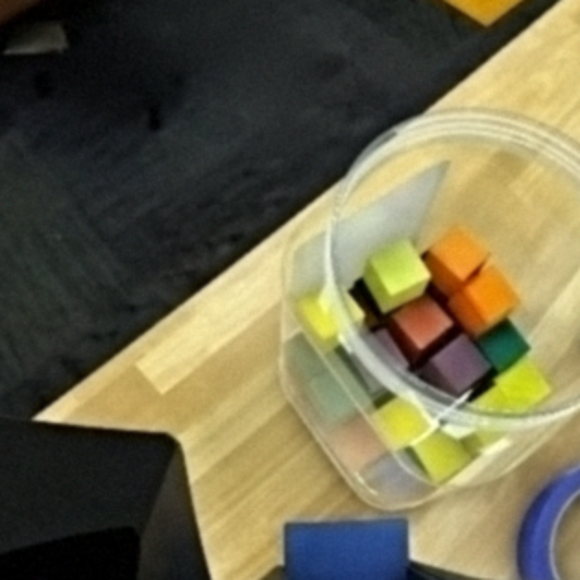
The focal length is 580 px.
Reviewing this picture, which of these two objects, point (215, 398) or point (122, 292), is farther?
point (122, 292)

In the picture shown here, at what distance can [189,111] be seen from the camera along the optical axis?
1.38 m

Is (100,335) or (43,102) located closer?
(100,335)

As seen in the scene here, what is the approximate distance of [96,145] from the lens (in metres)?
1.34

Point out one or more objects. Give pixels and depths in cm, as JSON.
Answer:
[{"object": "reddish-brown cube", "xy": [423, 327], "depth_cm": 31.2}, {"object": "blue cube", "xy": [364, 562], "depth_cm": 11.1}, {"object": "orange cube", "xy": [497, 298], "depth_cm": 29.1}, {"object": "yellow-green cube", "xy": [388, 272], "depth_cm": 29.7}, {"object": "clear jar", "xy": [567, 207], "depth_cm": 23.1}]

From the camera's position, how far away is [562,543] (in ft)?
1.01

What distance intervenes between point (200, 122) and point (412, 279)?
46.45 inches

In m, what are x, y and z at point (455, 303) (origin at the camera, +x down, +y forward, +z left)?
(0.009, 0.306, -0.089)

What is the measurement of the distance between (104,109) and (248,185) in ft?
1.49

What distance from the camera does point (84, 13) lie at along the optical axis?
155.0 cm

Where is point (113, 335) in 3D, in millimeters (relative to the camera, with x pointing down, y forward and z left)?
(99, 1141, 355)

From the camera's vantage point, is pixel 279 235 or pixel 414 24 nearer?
pixel 279 235

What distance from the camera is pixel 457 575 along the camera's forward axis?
0.09 metres

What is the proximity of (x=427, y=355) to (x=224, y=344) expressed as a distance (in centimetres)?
12.5

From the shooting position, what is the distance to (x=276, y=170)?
1.31 m

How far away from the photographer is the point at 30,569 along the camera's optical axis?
2.9cm

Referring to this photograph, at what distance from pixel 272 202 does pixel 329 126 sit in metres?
0.26

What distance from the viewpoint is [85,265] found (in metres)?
1.20
